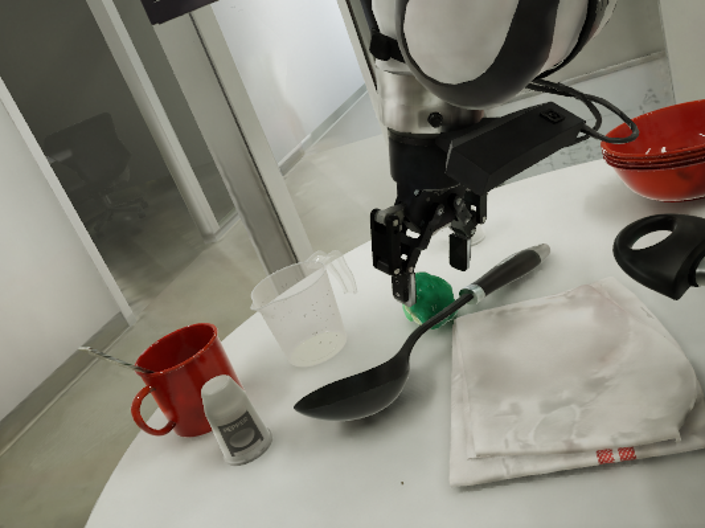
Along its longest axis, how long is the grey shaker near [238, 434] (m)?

0.078

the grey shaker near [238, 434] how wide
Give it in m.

0.039

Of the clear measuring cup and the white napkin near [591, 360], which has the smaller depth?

white napkin

